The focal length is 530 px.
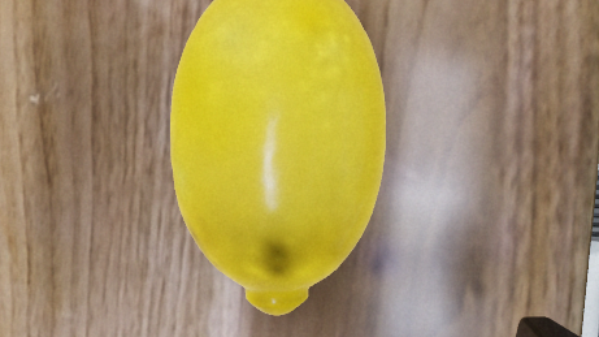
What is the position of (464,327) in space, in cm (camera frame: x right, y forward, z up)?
(5.3, 16.8, -5.1)

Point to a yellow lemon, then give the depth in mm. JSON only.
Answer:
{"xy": [255, 178], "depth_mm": 117}

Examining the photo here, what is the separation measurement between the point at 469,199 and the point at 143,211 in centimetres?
11.0

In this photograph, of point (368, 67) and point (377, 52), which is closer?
point (368, 67)

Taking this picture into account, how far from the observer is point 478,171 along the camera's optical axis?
16.4 centimetres

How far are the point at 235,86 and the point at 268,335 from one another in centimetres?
9.8

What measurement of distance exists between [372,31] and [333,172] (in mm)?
66

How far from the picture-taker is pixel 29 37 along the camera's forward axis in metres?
0.19

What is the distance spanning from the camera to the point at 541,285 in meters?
0.16

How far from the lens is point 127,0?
180 mm

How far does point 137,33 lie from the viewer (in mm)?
181

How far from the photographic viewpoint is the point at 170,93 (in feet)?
0.59

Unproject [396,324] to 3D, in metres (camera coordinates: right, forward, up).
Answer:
(0.032, 0.172, -0.051)

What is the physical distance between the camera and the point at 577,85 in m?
0.16

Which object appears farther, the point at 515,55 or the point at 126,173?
the point at 126,173

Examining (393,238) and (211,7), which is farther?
(393,238)

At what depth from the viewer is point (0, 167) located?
0.637 feet
